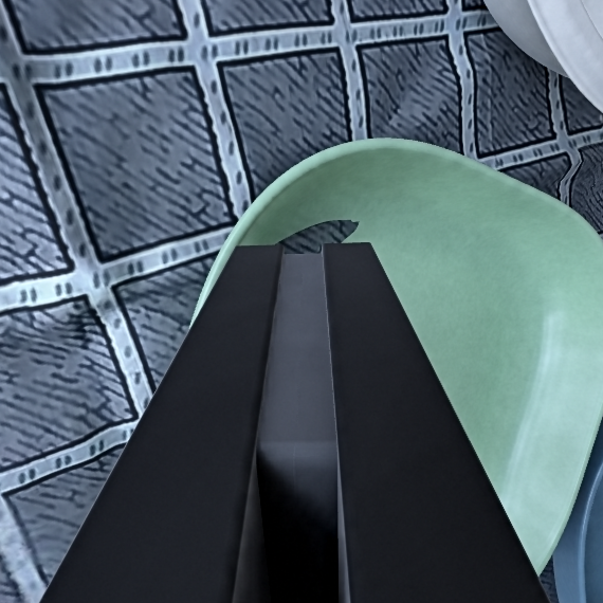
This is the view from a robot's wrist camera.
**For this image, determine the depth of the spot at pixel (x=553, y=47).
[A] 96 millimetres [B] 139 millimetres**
A

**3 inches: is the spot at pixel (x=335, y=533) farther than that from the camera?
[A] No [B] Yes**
A

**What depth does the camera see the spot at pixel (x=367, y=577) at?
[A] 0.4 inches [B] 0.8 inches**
B

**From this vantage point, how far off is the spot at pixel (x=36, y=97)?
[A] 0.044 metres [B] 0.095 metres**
B

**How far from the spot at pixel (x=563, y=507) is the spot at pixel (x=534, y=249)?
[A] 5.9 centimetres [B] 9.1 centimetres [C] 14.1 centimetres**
B

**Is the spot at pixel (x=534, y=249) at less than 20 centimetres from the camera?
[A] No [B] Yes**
B

